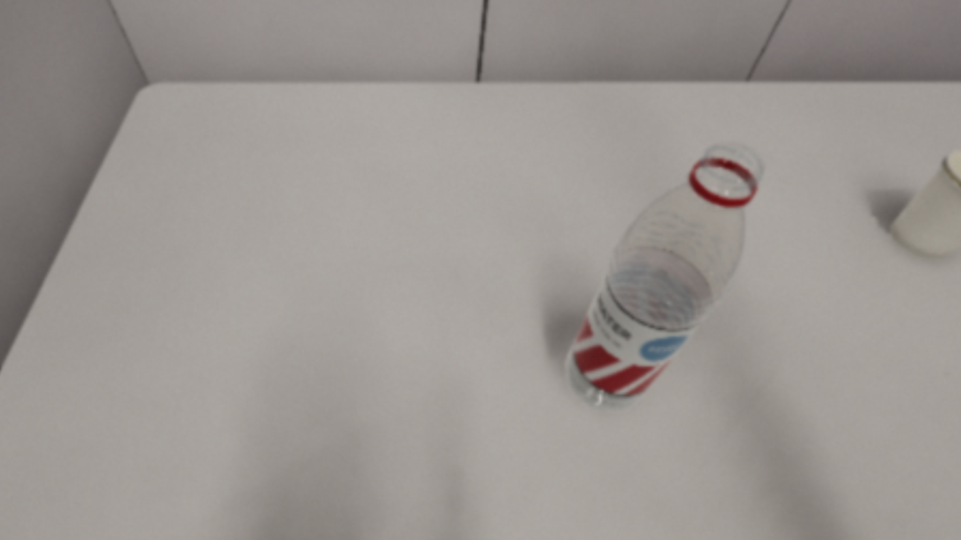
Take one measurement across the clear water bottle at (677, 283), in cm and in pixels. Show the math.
Physical size ≈ 6.4 cm
Opposite edges: (620, 237), (712, 311)
Apparent size = √((712 − 620)² + (311 − 237)²) = 118 px
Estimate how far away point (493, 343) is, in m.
0.435
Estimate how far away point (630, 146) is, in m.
0.607
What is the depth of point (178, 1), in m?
0.585
